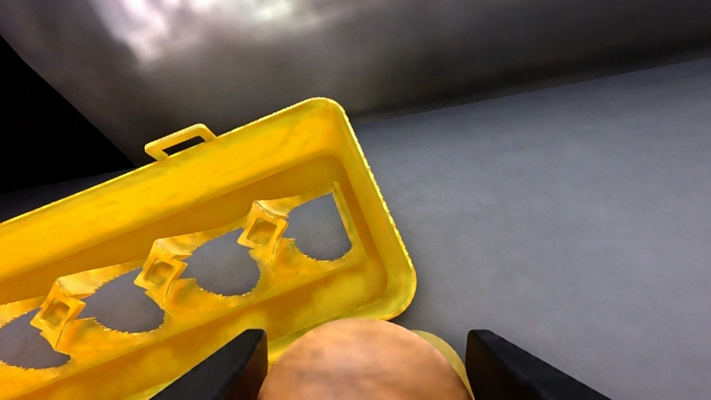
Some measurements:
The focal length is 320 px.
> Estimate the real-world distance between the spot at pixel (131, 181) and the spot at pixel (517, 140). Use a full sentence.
Measured point to point, the spot at pixel (131, 181) and the spot at pixel (517, 140) are 20.0 centimetres apart.
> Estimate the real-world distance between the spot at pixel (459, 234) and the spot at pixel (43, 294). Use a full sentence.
Measured point to point, the spot at pixel (459, 234) and the spot at pixel (43, 294) are 20.4 centimetres apart.
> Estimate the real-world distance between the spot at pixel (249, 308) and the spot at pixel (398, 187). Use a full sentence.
Measured point to point, the spot at pixel (249, 308) and the spot at pixel (398, 187) are 10.2 centimetres apart.
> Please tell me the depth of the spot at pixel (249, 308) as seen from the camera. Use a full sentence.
The z-distance from the camera to the spot at pixel (249, 308) is 14.1 centimetres.
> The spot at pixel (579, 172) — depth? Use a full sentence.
The spot at pixel (579, 172) has a depth from the camera of 16.1 centimetres.
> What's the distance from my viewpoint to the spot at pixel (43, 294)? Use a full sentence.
The spot at pixel (43, 294) has a depth from the camera of 15.4 centimetres.
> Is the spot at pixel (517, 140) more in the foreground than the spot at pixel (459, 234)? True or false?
false
